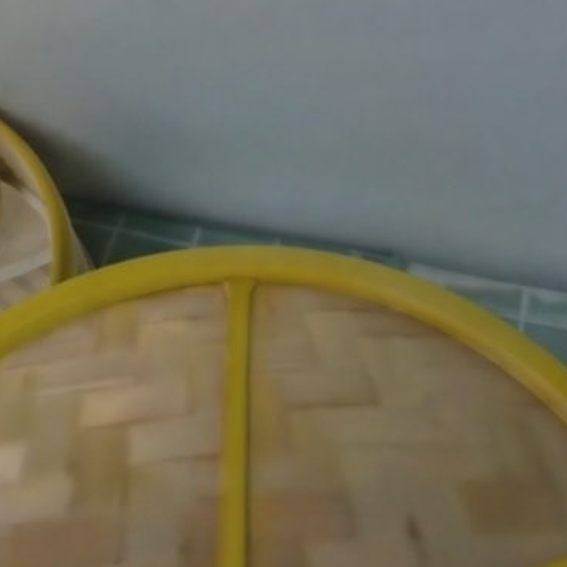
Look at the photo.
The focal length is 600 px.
Kindly provide the distance between the spot at pixel column 268, row 95 and the spot at pixel column 222, row 524.
A) 330 mm
B) 206 mm
C) 844 mm
D) 528 mm
B
Along the viewing direction, how far away is the spot at pixel column 268, row 95?
A) 283 mm
B) 82 mm
C) 152 mm
D) 44 mm
A
What depth would a depth sensor at the camera report for the spot at pixel column 303, row 289?
A) 127 mm
B) 191 mm
B
Estimate the true distance between the spot at pixel column 242, row 529 and the spot at pixel column 312, row 315.
A) 72 mm
B) 101 mm
A
Which object has the greater depth, the spot at pixel column 289, row 40 or the spot at pixel column 312, row 315?
A) the spot at pixel column 289, row 40
B) the spot at pixel column 312, row 315
A
How much is the distance from the spot at pixel column 307, row 43 to the spot at pixel column 303, row 289?
A) 195 mm
B) 73 mm
C) 119 mm
C
Camera distance of the spot at pixel column 307, row 43?
A) 91 mm
B) 153 mm
C) 258 mm
D) 435 mm
C
please estimate depth for the spot at pixel column 242, row 529
A) 131 mm
B) 23 mm
C) 74 mm
D) 41 mm
A
